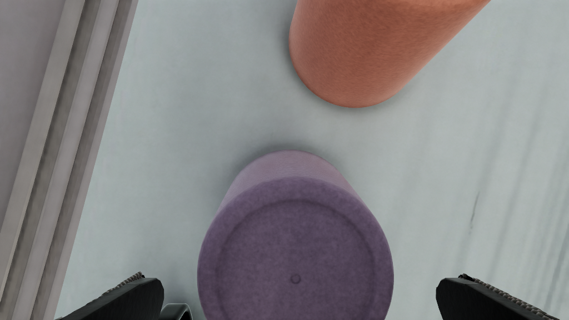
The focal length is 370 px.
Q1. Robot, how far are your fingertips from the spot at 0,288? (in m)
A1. The distance separating the spot at 0,288 from the fingertips is 0.282 m.

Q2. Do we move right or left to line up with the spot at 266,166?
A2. Relative to the end effector, the spot at 266,166 falls on the left.

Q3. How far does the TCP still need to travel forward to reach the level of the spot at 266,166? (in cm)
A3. The spot at 266,166 lies ahead of the gripper tips, along the gripper axis, by 5.4 cm.

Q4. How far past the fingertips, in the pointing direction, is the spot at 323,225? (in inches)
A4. For the fingertips to be even with the spot at 323,225, the arm must advance 0.4 in.

